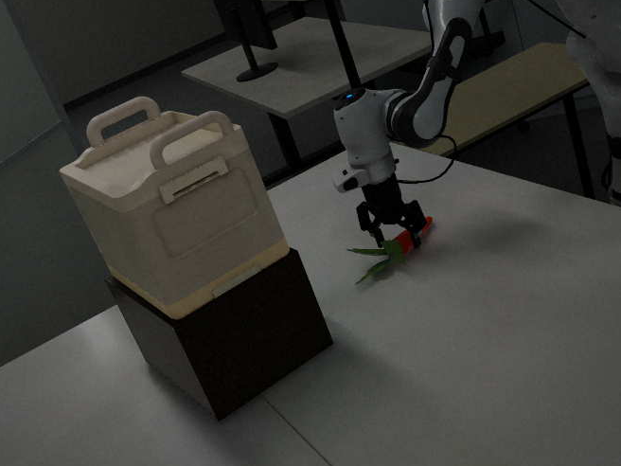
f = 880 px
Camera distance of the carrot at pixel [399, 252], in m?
I'd say 1.78 meters.
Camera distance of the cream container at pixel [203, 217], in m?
I'd say 1.47 meters.
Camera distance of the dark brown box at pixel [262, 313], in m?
I'd say 1.56 meters.
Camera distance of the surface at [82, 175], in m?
I'd say 1.57 meters.
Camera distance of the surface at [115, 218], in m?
I'd say 1.46 meters.
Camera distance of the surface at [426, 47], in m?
I'd say 3.41 meters.
